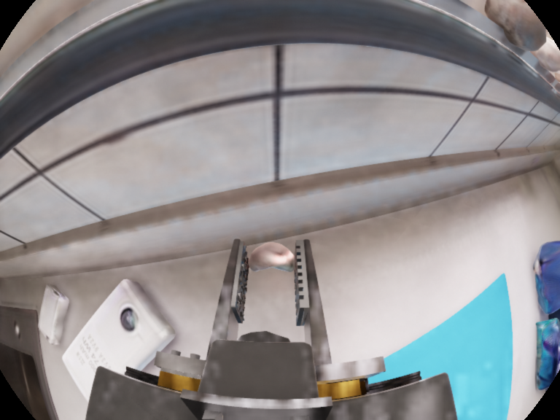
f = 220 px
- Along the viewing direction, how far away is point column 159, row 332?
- 14.2cm
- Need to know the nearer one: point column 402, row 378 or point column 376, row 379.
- point column 402, row 378
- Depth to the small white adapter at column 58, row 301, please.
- 14.9cm
